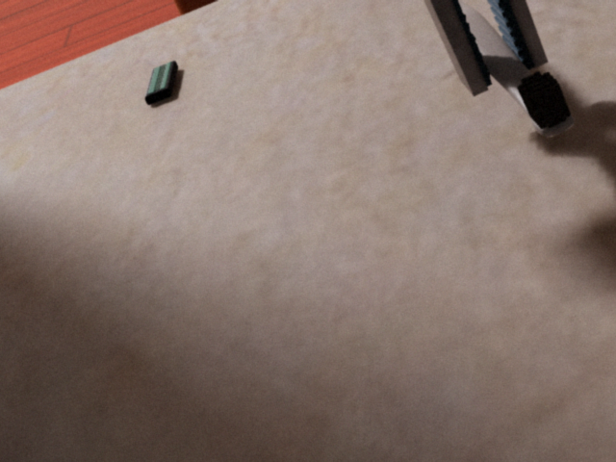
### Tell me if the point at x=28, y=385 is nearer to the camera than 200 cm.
yes

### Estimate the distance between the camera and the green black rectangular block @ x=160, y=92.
103.5 cm

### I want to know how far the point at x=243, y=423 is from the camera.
70.7 cm

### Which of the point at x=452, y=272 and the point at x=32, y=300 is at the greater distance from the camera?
the point at x=32, y=300

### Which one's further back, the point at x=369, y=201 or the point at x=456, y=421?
the point at x=369, y=201

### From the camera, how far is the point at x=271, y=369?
73.3 cm

